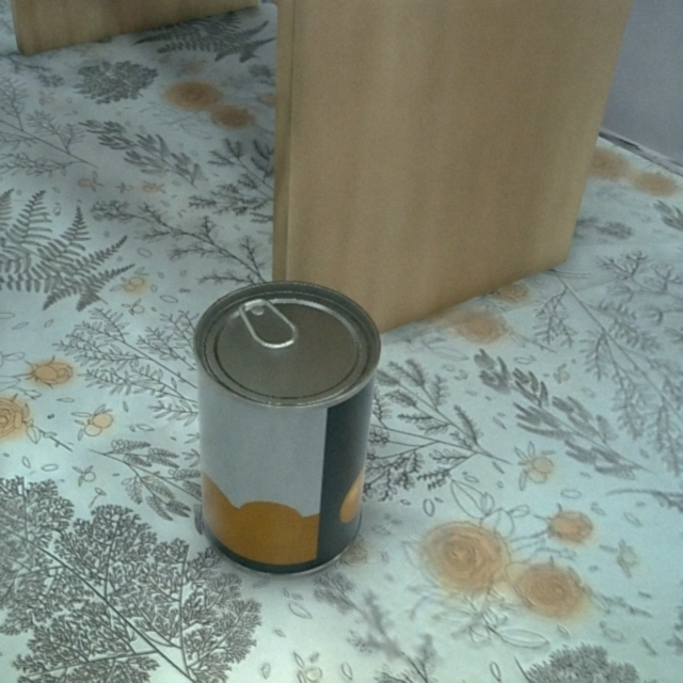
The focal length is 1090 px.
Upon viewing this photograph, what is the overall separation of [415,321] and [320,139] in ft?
0.515

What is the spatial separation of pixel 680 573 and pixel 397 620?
0.135 m

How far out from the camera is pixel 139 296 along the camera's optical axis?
0.617 m

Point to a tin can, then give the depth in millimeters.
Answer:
(260, 448), 425 millimeters

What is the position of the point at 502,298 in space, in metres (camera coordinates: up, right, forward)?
(0.025, 0.094, 0.635)

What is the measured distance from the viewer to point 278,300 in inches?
18.00

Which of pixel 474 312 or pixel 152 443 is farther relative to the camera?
pixel 474 312

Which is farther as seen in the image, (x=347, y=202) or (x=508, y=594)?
(x=347, y=202)

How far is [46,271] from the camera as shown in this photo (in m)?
0.629

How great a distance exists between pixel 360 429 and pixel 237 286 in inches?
8.30

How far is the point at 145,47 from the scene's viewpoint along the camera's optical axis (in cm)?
83.2

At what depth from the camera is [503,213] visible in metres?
0.599

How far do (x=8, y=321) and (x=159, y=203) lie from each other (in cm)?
13.6

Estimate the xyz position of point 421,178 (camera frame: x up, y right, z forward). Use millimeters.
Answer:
(81, 40, 544)

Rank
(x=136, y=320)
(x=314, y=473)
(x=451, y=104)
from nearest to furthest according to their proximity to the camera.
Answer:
(x=314, y=473) → (x=451, y=104) → (x=136, y=320)

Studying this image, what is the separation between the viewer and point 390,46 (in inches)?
18.88

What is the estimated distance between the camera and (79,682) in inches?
17.33

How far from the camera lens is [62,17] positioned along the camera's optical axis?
0.806 m
